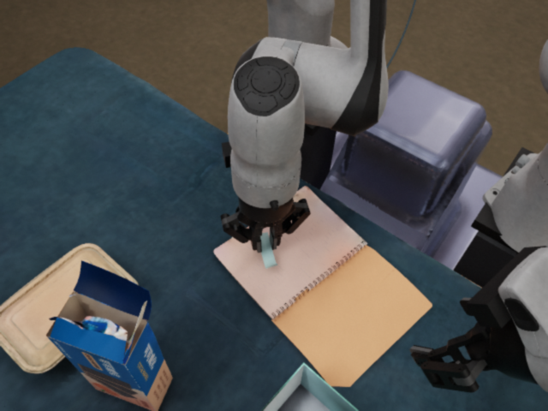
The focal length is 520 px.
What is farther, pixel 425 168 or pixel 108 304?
pixel 425 168

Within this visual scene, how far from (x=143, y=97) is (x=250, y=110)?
1.896ft

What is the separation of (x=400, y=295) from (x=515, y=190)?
0.246m

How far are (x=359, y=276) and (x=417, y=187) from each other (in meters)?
0.260

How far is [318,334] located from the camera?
76.8 cm

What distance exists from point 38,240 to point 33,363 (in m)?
0.235

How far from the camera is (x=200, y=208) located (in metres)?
0.897

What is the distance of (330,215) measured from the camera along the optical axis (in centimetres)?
88.8

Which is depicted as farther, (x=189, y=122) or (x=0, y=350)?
(x=189, y=122)

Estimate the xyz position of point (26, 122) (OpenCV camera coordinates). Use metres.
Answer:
(-0.477, -0.159, 1.003)

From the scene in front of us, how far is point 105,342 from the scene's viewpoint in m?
0.539

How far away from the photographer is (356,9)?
545mm

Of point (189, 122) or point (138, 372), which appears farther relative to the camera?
point (189, 122)

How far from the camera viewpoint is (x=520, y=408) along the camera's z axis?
0.718m

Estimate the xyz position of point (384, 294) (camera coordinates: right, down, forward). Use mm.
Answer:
(170, 137, 806)

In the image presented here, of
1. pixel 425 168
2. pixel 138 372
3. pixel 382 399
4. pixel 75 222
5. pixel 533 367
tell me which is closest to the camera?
pixel 533 367

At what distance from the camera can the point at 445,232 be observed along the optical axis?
128.3cm

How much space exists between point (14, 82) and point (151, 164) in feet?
1.217

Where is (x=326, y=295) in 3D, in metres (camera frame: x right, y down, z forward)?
(0.081, 0.139, 0.804)

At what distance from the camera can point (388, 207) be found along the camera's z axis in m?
1.081

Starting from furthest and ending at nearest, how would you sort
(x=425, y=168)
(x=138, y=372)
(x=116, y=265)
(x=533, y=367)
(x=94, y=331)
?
(x=425, y=168) > (x=116, y=265) > (x=138, y=372) > (x=94, y=331) > (x=533, y=367)

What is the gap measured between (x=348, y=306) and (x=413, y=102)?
0.442m

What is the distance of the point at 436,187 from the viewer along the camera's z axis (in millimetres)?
970
